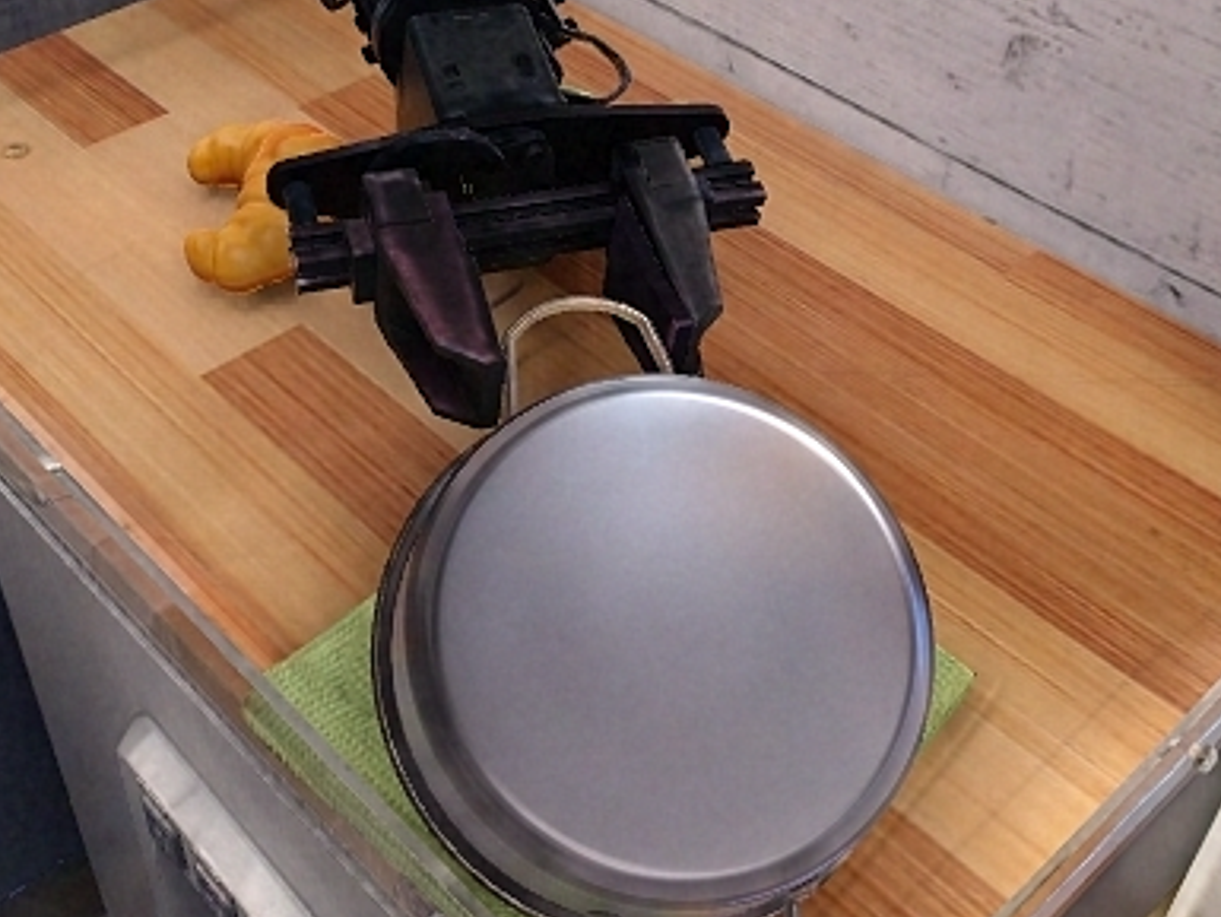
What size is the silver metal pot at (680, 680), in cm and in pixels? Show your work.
Actual span ~ 9.5 cm
Opposite edges: (527, 916), (792, 412)
Span in pixels = sqrt((792 - 527)**2 + (916 - 412)**2) = 569 px
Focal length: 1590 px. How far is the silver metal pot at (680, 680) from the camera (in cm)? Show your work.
Distance = focal length * actual span / span in pixels = 1590 * 9.5 / 569 = 26.5 cm
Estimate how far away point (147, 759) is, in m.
0.439
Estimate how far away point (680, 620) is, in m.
0.257
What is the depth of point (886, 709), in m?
0.256
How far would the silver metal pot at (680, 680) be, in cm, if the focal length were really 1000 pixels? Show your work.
Distance = focal length * actual span / span in pixels = 1000 * 9.5 / 569 = 16.7 cm
